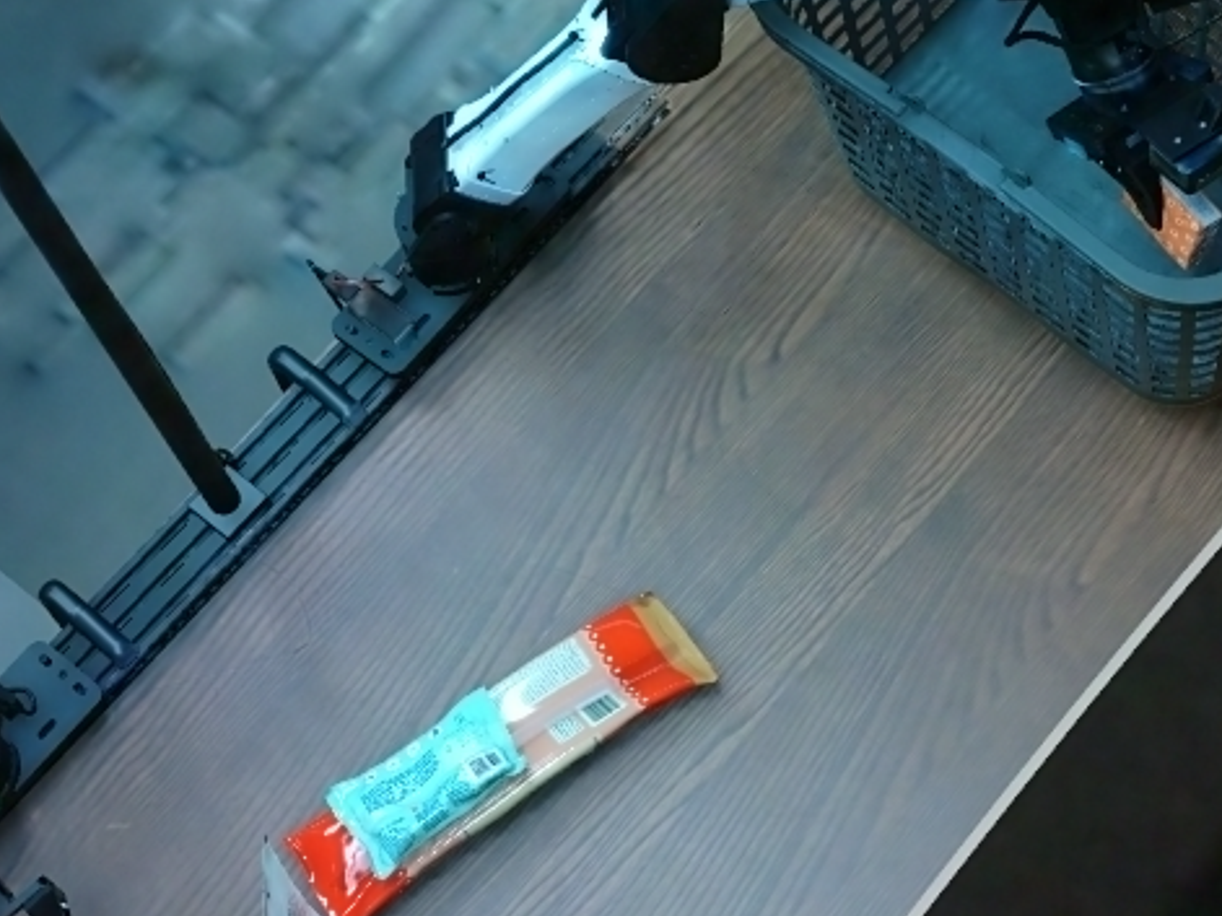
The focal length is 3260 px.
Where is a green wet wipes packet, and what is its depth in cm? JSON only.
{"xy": [447, 792], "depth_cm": 217.8}
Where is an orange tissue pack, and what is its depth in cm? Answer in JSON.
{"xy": [1194, 211], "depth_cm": 220.0}
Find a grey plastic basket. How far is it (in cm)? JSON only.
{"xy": [961, 84], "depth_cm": 243.8}
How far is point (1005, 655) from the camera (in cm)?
225.0
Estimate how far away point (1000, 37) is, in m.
2.454
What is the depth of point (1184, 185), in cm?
212.2
